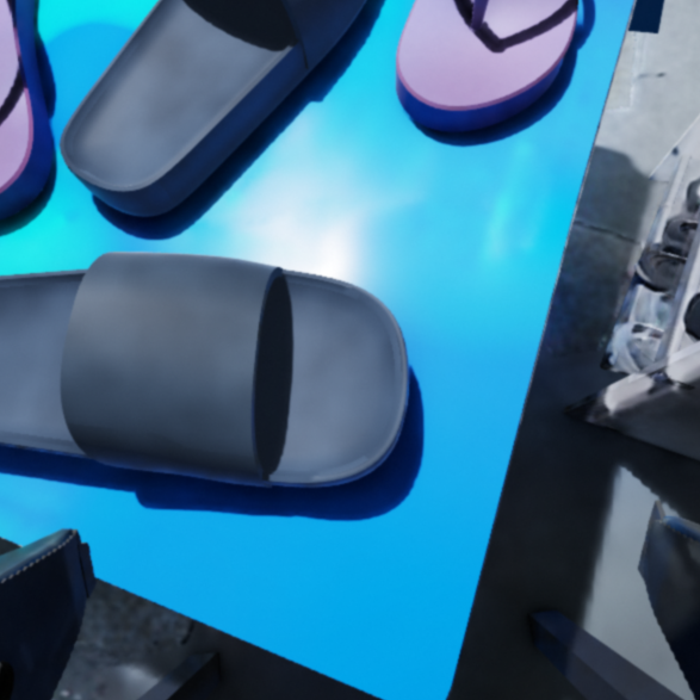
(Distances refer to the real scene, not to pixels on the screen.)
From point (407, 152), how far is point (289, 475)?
184 mm

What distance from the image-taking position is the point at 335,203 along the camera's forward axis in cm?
26.4

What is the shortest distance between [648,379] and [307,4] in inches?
25.45

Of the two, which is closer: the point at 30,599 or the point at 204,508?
the point at 30,599

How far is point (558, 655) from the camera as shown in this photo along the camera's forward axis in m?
0.725

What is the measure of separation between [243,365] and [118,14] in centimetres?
27.3

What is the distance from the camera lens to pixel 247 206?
0.876ft

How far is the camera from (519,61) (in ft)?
0.845

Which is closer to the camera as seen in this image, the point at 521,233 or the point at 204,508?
the point at 204,508

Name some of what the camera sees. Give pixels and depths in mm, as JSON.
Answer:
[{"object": "dark gray slide sandal", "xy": [196, 375], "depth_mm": 185}]

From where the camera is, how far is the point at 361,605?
20.7cm

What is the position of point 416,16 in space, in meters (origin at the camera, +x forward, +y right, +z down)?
(0.271, 0.037, -0.184)

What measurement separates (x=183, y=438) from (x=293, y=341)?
0.216 feet

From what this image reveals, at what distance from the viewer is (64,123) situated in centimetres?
29.3

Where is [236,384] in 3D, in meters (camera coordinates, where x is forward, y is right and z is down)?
(0.186, -0.043, 0.013)

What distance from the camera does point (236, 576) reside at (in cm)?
21.4

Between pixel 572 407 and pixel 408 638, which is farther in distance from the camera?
pixel 572 407

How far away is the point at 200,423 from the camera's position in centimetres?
18.5
